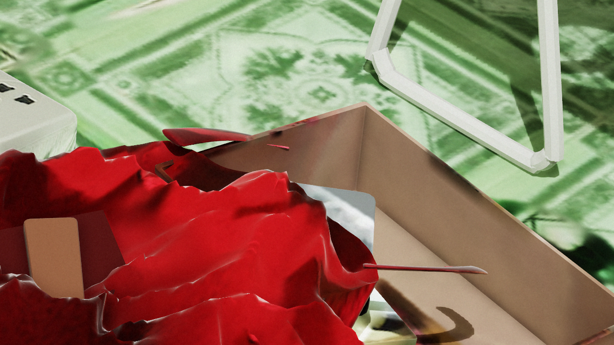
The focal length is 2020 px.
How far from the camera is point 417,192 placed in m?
1.390

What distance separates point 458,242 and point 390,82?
0.709ft

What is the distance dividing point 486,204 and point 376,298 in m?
0.104

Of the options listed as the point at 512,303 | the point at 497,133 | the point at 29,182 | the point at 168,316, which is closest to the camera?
the point at 168,316

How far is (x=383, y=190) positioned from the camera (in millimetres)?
1422

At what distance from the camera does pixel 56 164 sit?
1278mm

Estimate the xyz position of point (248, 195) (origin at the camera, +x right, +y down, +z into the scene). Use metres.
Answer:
(-0.036, 0.014, 1.235)

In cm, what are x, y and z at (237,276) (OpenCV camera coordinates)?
(-4.1, 6.1, 118.2)

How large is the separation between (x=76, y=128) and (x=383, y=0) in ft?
0.883

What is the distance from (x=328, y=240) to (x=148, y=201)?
0.116m

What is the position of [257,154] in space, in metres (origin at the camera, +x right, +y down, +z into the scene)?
(-0.033, -0.012, 1.358)

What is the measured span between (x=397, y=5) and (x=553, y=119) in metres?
0.159

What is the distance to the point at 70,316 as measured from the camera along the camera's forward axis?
1.144 meters

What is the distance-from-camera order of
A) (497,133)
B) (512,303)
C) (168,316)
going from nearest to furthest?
(168,316), (512,303), (497,133)

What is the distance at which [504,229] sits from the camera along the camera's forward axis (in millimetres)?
1325

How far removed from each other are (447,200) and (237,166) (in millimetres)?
144

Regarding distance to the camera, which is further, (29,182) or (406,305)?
(406,305)

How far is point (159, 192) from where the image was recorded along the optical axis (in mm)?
1248

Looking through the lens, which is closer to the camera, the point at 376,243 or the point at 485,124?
the point at 376,243

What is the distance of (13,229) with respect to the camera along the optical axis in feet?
4.030

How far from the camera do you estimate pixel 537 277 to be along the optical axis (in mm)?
1316

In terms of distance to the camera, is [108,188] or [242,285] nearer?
[242,285]

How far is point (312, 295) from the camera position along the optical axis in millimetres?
1185
